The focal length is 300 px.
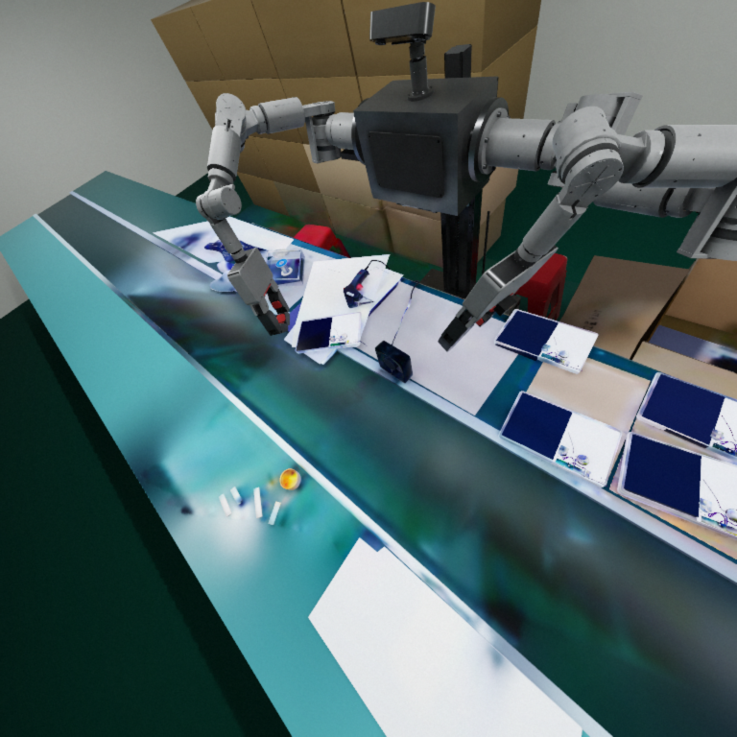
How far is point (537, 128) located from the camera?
2.141 ft

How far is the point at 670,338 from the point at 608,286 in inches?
17.30

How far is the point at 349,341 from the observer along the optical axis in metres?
1.110

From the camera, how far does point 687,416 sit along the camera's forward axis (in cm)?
74.2

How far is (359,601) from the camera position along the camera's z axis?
712 mm

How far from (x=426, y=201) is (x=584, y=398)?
71.3cm

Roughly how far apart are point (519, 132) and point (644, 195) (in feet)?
0.964

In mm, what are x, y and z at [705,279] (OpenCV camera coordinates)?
(1291, -340, 1165)

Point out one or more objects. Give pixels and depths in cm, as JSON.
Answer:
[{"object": "white rectangular sheet", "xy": [384, 606], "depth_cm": 69.6}, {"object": "blue-white rectangular panel", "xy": [530, 339], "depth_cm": 95.4}]

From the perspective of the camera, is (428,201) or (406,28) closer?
(406,28)

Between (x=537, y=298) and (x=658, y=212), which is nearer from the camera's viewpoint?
(x=658, y=212)

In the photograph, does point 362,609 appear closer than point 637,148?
No

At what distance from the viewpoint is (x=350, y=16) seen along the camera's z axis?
4.670ft

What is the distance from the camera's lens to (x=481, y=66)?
1.242 metres

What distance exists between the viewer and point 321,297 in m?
1.293

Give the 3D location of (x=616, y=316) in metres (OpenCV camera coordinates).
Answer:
(0.854, -0.180, 1.048)

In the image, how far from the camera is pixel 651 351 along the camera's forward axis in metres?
0.940

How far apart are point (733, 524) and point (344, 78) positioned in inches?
92.63
